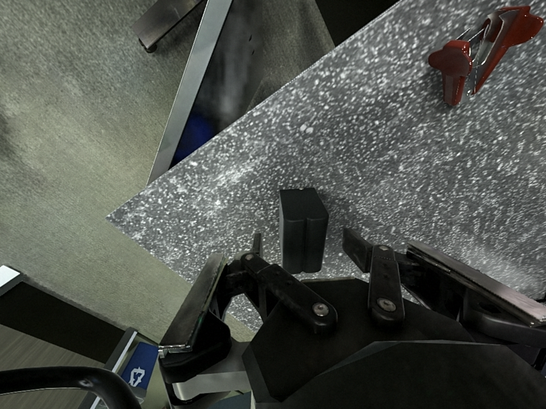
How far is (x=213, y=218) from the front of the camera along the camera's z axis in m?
0.222

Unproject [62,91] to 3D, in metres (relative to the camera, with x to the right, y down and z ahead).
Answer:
(-1.011, -0.543, 0.855)

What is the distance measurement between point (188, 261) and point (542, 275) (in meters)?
0.578

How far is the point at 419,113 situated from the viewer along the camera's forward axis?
175mm

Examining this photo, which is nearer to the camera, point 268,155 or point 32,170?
point 268,155

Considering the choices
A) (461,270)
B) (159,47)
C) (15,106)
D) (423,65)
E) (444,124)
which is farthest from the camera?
(15,106)

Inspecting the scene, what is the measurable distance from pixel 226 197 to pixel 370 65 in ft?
0.615

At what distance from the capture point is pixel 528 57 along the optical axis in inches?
6.19

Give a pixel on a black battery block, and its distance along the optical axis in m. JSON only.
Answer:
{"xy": [300, 243], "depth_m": 0.165}

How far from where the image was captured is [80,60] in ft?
2.637

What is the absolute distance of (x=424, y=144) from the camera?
0.621 feet

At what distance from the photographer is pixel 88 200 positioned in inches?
44.25

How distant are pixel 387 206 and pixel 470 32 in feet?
0.543

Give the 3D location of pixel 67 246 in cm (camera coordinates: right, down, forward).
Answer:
(-148.1, 30.2, 128.4)

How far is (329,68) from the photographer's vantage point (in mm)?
155

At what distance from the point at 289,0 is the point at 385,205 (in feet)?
3.274

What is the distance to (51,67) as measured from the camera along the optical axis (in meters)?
0.812

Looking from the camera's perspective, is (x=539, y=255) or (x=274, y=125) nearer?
(x=274, y=125)
